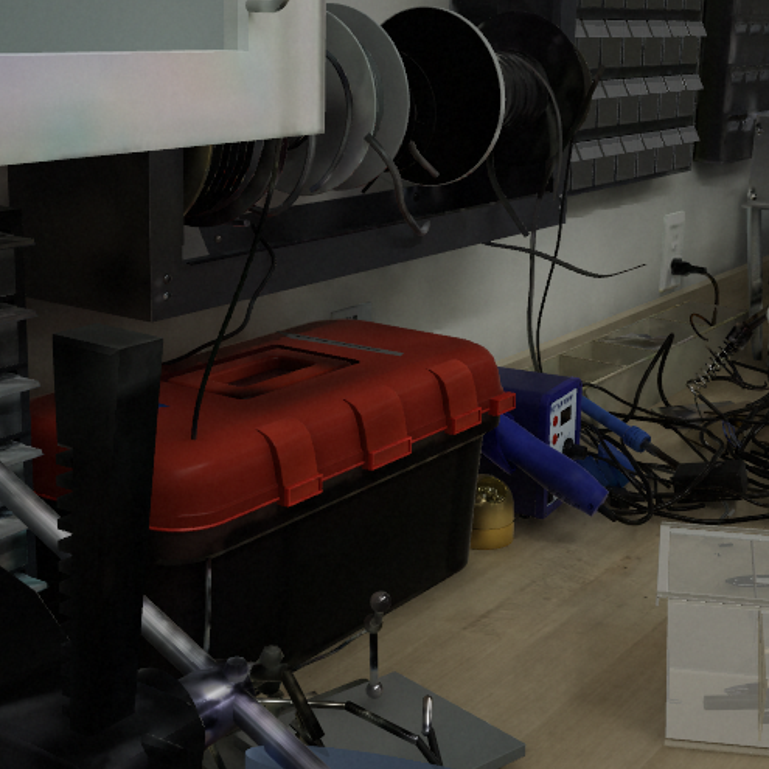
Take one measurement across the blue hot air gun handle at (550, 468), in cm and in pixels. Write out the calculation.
Actual size ≈ 14.3 cm
Edge pixels: (498, 431), (614, 514)
Size in the image = √((614 - 498)² + (514 - 431)²) = 143 px
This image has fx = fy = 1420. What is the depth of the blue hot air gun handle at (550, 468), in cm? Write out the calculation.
Distance = focal length · actual size / size in the image = 1420 · 14.3 / 143 = 142.0 cm
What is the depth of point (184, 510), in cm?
99.2
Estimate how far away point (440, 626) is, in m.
1.24
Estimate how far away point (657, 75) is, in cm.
203.3
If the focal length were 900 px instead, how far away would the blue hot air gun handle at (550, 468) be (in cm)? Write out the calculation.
Distance = focal length · actual size / size in the image = 900 · 14.3 / 143 = 90.0 cm
